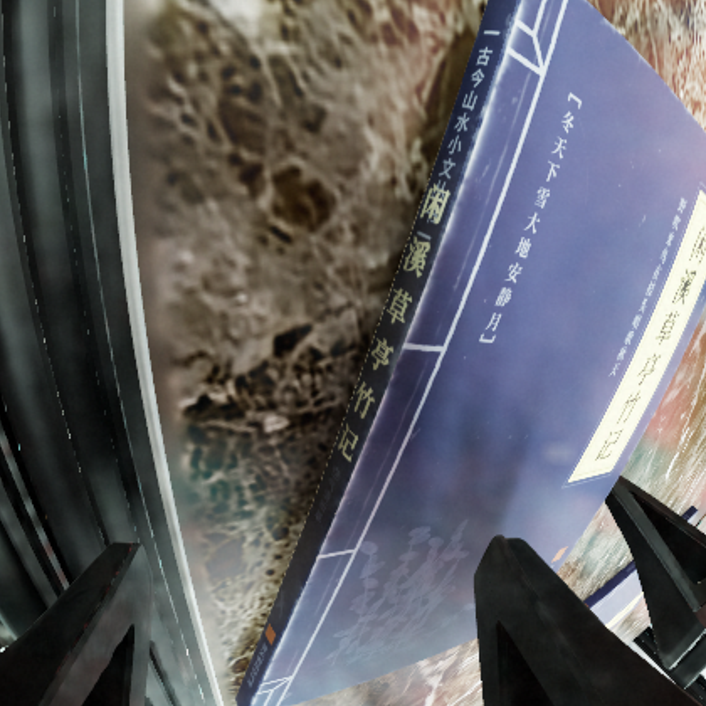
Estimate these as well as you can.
Pick the nearer of the point at (631,367) and the point at (542,399).
the point at (542,399)
In terms of depth, which comes first from the camera: the point at (437,148) or the blue-purple book near (605,249)?
the point at (437,148)
Does the point at (484,41) appear deeper in the image than the point at (580,458)? (yes/no)
no
Any idea how far the blue-purple book near (605,249) is from the point at (484,41)? Answer in m.
roughly 0.054m
Where along the depth axis is the point at (22,283), counting from the camera? Answer in m.
roughly 0.076m
What distance is the point at (352,326) from the camera at? Answer in m.
roughly 0.089m
Tell me the distance between the point at (352,326) and the point at (631,367). Answer in m.
roughly 0.094m
